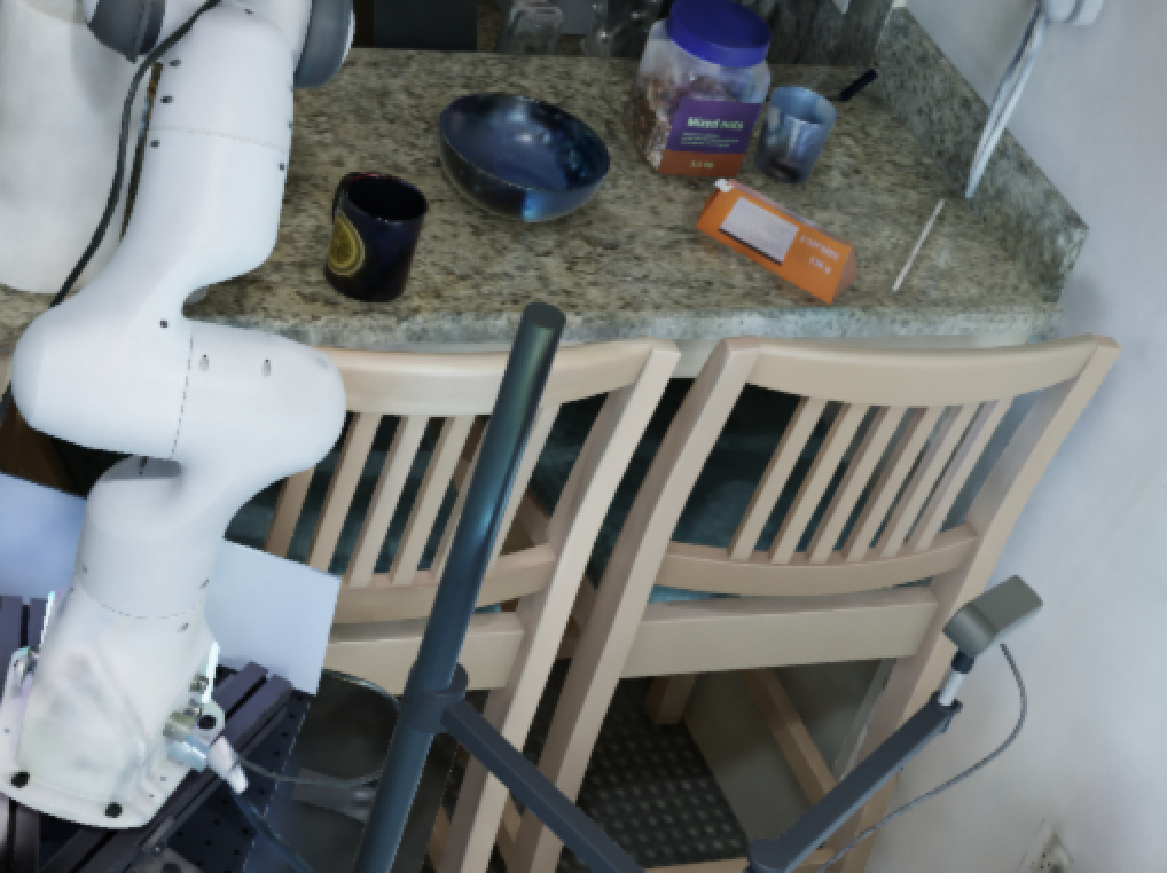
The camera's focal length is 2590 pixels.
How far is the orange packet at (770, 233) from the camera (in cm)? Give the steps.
Actual size ≈ 17.9 cm
Edge pixels: (708, 197), (852, 280)
Size in the image = √((852 − 708)² + (280 − 197)²) = 166 px
Distance = focal length × actual size ÷ size in the image = 2590 × 17.9 ÷ 166 = 279.3 cm
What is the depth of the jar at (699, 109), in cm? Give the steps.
Actual size ≈ 14.9 cm
Edge pixels: (630, 85), (753, 128)
Size in the image = √((753 − 630)² + (128 − 85)²) = 130 px
Distance = focal length × actual size ÷ size in the image = 2590 × 14.9 ÷ 130 = 296.9 cm
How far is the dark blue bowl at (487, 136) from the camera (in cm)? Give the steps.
Actual size ≈ 18.5 cm
Edge pixels: (438, 130), (600, 184)
Size in the image = √((600 − 438)² + (184 − 130)²) = 171 px
Distance = focal length × actual size ÷ size in the image = 2590 × 18.5 ÷ 171 = 280.2 cm
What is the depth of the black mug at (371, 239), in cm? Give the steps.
Actual size ≈ 12.6 cm
Edge pixels: (356, 299), (388, 174)
Size in the image = √((388 − 356)² + (299 − 174)²) = 129 px
Distance = focal length × actual size ÷ size in the image = 2590 × 12.6 ÷ 129 = 253.0 cm
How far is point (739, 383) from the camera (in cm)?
254.6
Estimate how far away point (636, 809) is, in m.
3.489
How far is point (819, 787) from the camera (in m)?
3.248
